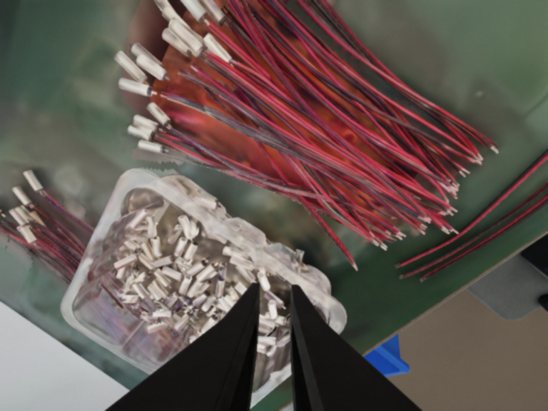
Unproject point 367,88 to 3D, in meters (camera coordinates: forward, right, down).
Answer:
(0.129, 0.044, -0.055)

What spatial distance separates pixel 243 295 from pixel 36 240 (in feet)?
0.608

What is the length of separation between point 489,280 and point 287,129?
84.4 centimetres

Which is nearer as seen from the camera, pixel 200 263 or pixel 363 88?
pixel 363 88

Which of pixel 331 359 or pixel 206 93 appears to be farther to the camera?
pixel 206 93

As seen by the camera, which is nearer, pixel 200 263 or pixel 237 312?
pixel 237 312

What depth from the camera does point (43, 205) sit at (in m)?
0.195

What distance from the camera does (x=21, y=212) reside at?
0.615 ft

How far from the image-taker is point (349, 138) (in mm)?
143

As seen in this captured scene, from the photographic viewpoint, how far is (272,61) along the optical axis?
0.398ft

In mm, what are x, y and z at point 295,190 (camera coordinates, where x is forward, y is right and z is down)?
(145, 11, -8)

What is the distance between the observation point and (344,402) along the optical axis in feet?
0.155

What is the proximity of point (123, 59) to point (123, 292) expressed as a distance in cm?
14.7

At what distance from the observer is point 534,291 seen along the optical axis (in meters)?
0.718

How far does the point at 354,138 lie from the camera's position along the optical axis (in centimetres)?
14.2

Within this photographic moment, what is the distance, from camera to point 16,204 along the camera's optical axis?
0.198 metres

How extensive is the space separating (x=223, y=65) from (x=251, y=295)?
0.309 ft

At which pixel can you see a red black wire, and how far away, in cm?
[486,211], 14.5 cm
